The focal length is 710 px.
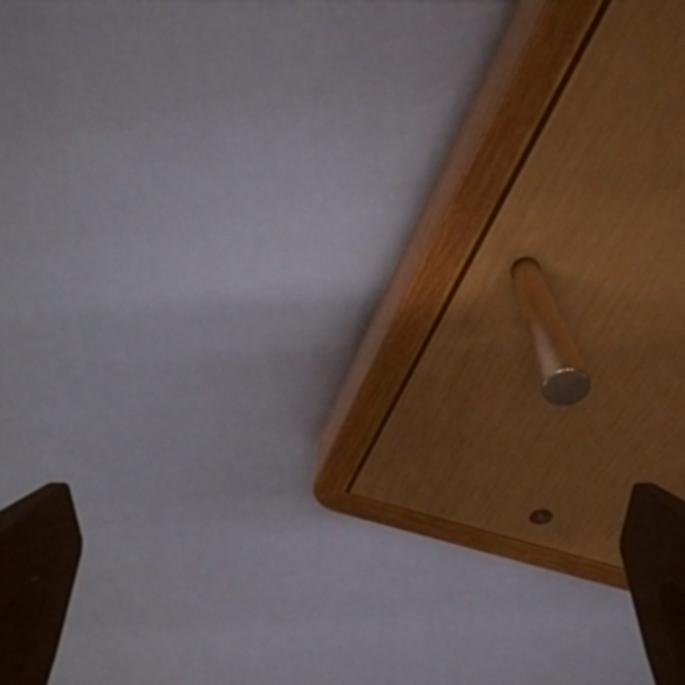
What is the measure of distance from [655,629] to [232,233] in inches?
4.69

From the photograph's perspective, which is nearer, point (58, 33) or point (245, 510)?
point (58, 33)

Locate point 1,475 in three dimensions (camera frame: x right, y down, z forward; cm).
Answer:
(-10.7, 4.2, 22.1)

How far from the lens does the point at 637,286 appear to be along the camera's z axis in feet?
0.491

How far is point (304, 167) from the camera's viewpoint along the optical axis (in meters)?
0.159

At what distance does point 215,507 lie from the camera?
8.91 inches

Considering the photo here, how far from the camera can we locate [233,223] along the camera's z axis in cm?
16.8

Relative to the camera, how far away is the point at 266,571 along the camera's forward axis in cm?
24.4

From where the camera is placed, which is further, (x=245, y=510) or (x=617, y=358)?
(x=245, y=510)

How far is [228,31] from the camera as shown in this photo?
0.470 ft

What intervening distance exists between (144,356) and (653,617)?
138mm

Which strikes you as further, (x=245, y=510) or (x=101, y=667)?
(x=101, y=667)

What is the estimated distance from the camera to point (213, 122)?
0.506 ft

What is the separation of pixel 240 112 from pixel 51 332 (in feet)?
0.266

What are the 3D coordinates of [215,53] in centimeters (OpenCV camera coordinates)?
(-2.6, -6.0, 14.6)

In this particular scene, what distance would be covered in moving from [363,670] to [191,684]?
0.235 ft

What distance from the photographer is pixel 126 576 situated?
24.9cm

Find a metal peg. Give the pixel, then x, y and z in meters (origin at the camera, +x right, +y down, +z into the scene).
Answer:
[548,326], at (0.036, -0.003, 0.125)
